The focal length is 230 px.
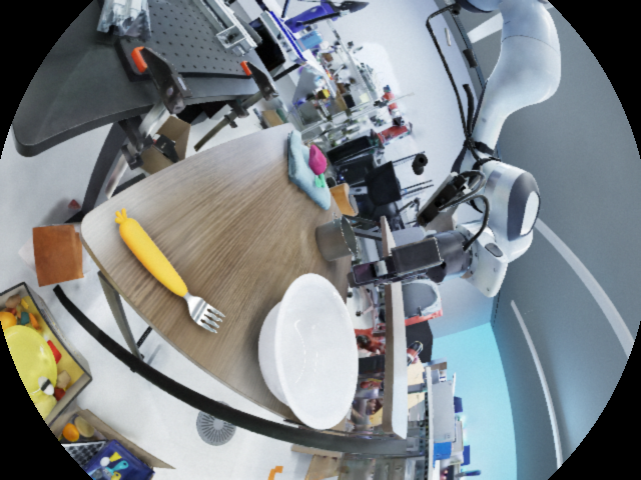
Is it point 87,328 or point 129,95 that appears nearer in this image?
point 129,95

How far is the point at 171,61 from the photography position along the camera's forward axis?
0.183 meters

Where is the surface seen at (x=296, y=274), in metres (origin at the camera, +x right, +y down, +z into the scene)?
(-0.042, 0.061, 0.398)

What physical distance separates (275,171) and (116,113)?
33.2cm

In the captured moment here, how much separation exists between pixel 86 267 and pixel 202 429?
0.738 meters

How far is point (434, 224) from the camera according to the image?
1.153 feet

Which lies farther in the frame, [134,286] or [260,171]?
[260,171]

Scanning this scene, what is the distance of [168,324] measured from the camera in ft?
0.551

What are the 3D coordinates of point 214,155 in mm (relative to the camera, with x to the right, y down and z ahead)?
(-154, -124, 293)

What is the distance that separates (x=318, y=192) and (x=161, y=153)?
0.699 m

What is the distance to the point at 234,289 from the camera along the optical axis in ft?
0.854

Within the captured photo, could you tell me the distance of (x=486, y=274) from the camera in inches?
9.98

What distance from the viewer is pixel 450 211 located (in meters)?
0.302

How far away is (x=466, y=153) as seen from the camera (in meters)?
0.331

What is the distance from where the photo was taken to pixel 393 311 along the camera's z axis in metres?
0.406

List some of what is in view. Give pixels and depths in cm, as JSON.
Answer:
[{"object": "white bowl", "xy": [298, 376], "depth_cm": 29.6}, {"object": "orange handled fork", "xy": [135, 232], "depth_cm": 14.8}, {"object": "light blue folded towel", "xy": [303, 174], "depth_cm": 49.2}, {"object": "stainless steel pot", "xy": [343, 240], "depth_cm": 48.5}]

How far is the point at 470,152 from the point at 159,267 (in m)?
0.471

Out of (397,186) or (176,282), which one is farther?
(397,186)
